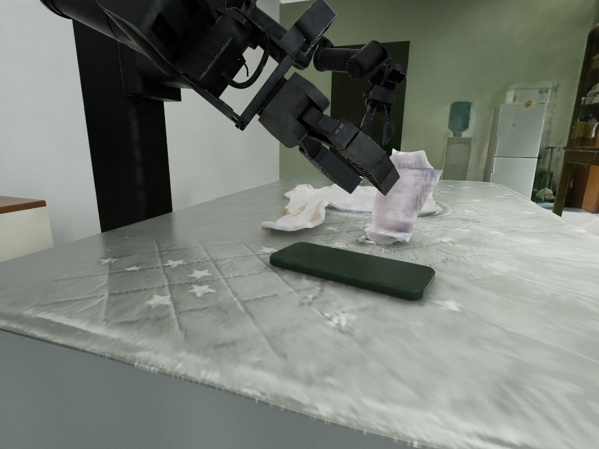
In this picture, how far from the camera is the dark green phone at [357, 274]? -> 30.6 centimetres
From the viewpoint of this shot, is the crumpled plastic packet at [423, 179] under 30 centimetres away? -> no
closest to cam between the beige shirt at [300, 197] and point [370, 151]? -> point [370, 151]
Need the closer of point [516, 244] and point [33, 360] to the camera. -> point [33, 360]
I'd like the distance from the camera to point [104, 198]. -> 105.5 centimetres
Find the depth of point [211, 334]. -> 23.0 centimetres
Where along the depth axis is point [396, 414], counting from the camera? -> 16.4 centimetres
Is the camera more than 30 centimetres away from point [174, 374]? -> no
